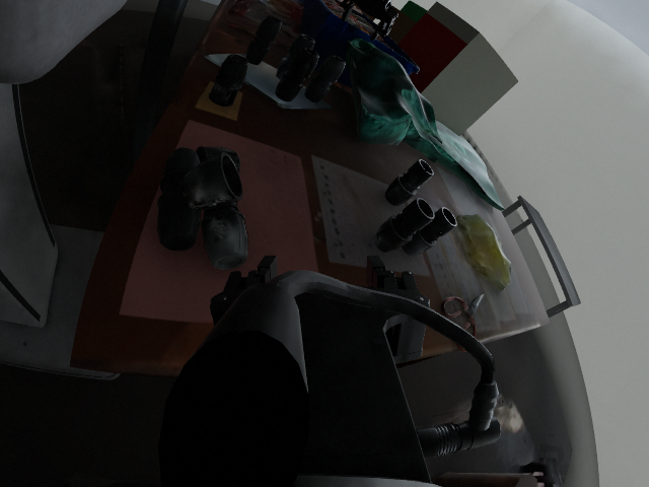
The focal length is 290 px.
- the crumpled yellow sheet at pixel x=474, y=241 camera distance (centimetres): 63.9
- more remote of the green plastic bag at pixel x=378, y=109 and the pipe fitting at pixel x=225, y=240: green plastic bag
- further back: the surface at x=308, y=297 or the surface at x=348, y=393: surface at x=308, y=297
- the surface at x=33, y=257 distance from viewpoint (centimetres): 39.0
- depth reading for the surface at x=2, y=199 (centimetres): 24.4
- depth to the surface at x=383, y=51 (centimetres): 66.2
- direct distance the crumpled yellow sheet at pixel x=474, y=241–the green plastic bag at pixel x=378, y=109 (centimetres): 38.2
